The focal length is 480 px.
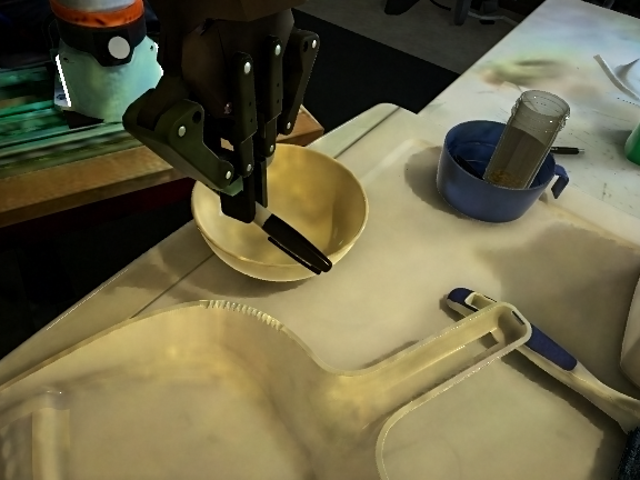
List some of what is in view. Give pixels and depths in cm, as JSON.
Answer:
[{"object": "white paper sheet", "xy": [633, 85], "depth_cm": 87.0}, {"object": "clear container", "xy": [533, 133], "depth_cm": 43.0}]

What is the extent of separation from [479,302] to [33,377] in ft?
1.061

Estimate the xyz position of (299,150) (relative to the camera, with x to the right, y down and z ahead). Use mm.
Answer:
(-19, -81, 438)

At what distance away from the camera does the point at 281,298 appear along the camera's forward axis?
15.35 inches

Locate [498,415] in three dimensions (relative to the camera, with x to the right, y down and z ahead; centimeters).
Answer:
(12.5, 12.3, 34.1)

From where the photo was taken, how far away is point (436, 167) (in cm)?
52.5

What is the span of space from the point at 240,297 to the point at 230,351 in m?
0.061

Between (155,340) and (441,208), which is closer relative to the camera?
(155,340)

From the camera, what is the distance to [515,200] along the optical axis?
443 mm

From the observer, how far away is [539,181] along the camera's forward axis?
0.486 m

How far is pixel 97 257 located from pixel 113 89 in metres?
1.104

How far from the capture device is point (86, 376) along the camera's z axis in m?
0.319

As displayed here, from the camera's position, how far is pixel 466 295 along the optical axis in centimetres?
39.0

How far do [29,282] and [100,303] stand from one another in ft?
4.264

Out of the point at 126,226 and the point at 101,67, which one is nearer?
the point at 101,67

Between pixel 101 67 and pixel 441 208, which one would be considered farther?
pixel 101 67

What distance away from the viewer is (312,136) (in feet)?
2.840

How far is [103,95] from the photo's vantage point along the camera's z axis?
717 millimetres
